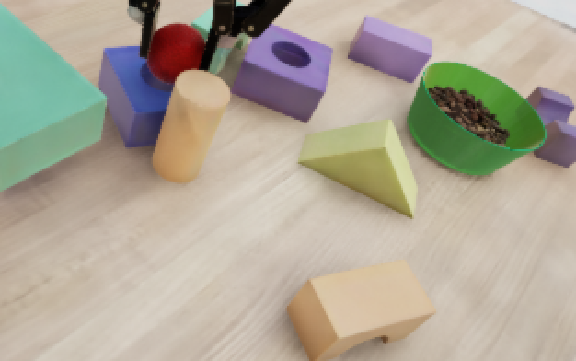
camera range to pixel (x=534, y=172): 559 mm
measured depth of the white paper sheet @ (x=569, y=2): 944 mm
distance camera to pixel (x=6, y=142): 248 mm
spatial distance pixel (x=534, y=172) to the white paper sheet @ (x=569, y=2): 528 mm
